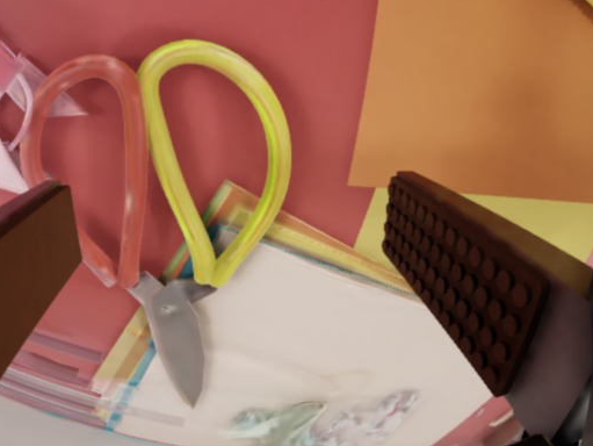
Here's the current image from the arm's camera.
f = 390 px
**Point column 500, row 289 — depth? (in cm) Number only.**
5.0

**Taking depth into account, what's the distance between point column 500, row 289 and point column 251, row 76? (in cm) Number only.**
10.5

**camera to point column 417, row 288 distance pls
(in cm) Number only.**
7.7

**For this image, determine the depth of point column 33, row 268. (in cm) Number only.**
6.0

